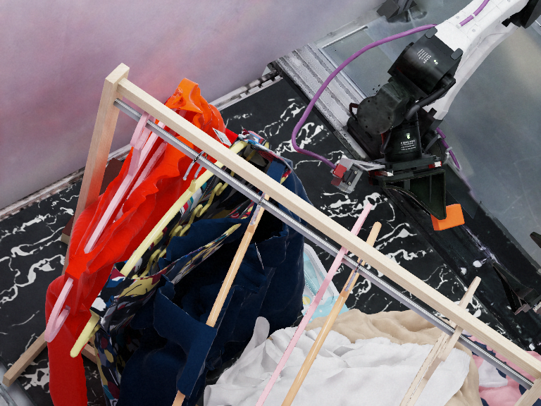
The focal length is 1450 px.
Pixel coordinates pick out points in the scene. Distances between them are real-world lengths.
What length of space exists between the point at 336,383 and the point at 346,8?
0.79m

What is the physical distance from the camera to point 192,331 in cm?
167.3

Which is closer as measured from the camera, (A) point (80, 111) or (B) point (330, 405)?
(B) point (330, 405)

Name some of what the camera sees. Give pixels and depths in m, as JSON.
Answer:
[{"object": "orange block", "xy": [439, 225], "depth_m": 2.213}, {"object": "beige hanger", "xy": [446, 347], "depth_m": 1.609}, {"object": "pink hanger", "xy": [137, 140], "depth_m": 1.690}, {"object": "wooden clothes rack", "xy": [325, 224], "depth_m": 1.622}, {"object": "light orange hanger", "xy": [310, 355], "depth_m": 1.669}, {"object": "yellow hanger", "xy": [192, 189], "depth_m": 1.738}]

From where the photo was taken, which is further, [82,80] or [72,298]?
[82,80]

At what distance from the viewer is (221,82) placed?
2.46m

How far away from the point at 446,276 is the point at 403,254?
0.08 m

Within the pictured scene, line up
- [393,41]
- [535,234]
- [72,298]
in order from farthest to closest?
[393,41] > [535,234] > [72,298]

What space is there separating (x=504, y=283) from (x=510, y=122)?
53.4cm

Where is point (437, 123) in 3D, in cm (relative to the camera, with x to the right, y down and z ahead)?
(27.1, -12.9, 235.8)

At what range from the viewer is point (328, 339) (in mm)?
2169

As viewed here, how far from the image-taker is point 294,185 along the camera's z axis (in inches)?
73.90

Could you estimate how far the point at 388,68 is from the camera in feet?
8.51

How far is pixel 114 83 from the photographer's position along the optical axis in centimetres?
165.6

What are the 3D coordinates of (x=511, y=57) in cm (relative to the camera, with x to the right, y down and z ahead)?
(44.4, -26.9, 267.8)

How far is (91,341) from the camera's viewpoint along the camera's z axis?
7.027ft

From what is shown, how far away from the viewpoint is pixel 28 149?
2.18 metres
